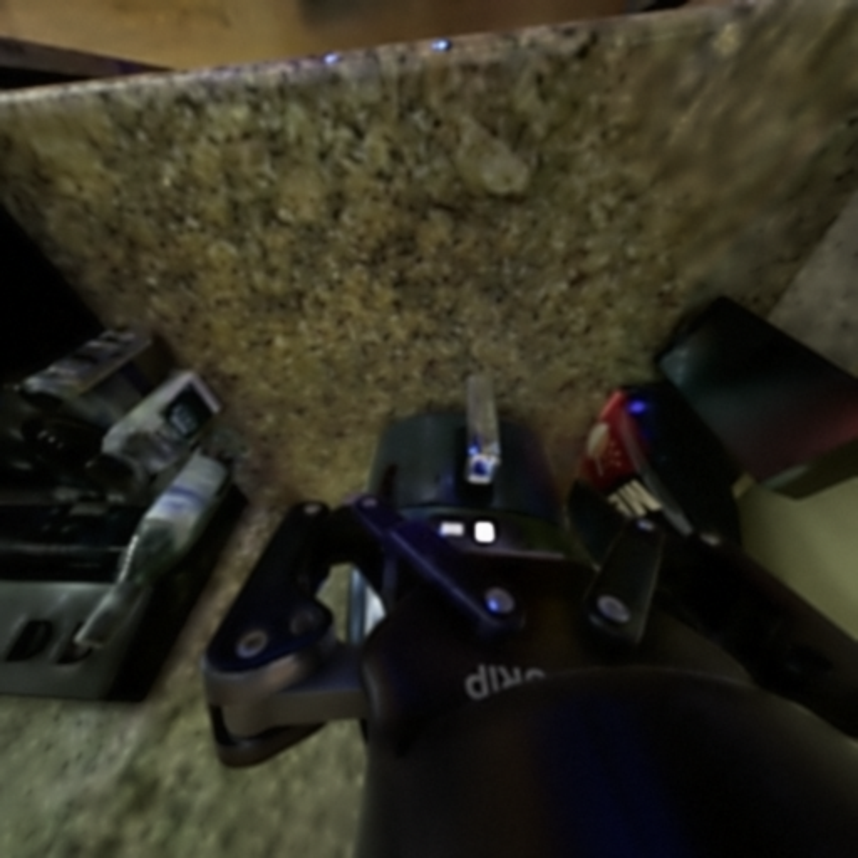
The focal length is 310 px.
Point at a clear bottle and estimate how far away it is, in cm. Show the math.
Location: (165, 535)
Opposite edges: (162, 493), (204, 526)
Apparent span = √((204 − 162)² + (526 − 493)²) = 53 px
Real span ≈ 6.9 cm
Distance = focal length × real span ÷ apparent span = 310 × 6.9 ÷ 53 = 40.4 cm
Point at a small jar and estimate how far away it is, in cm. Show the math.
Location: (101, 351)
Opposite edges: (67, 378), (145, 331)
Apparent span = √((145 − 67)² + (378 − 331)²) = 91 px
Real span ≈ 10.3 cm
Distance = focal length × real span ÷ apparent span = 310 × 10.3 ÷ 91 = 35.1 cm
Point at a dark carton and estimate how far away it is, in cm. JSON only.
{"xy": [800, 426], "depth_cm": 22.9}
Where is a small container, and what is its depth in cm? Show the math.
Location: (178, 404)
Opposite edges: (132, 457), (204, 385)
Apparent span = √((204 − 132)² + (457 − 385)²) = 102 px
Real span ≈ 13.2 cm
Distance = focal length × real span ÷ apparent span = 310 × 13.2 ÷ 102 = 40.1 cm
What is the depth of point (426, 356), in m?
0.41
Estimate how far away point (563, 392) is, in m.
0.43
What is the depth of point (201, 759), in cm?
40.4
